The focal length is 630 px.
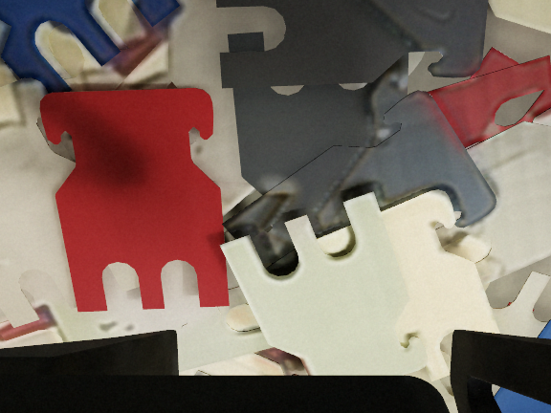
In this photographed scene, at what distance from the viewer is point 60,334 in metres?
0.240

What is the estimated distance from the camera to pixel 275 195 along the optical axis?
0.689 feet

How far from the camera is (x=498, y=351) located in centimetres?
12.4

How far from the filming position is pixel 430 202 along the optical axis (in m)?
0.212

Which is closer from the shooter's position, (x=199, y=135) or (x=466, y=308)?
(x=199, y=135)

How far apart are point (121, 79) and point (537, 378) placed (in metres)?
0.148

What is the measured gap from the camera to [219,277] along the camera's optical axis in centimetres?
22.4

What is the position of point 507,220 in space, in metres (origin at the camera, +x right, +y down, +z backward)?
(0.083, 0.005, -0.223)

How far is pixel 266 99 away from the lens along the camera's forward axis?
197 millimetres

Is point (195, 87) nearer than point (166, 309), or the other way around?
point (195, 87)

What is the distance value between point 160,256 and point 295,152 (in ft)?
0.198

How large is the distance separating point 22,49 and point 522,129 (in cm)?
16.1

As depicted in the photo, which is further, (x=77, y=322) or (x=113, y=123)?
(x=77, y=322)

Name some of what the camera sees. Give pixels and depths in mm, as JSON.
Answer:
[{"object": "dark grey plate", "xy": [326, 116], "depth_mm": 201}, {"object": "light grey plate", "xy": [18, 228], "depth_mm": 217}, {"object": "pale green plate", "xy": [355, 337], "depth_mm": 234}, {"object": "cream plate", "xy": [451, 293], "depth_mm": 229}]

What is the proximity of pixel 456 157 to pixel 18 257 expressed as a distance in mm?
154

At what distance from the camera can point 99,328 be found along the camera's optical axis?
23.9 cm

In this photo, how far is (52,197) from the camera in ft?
0.698

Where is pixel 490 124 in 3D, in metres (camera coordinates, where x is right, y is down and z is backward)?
(0.071, -0.027, -0.208)
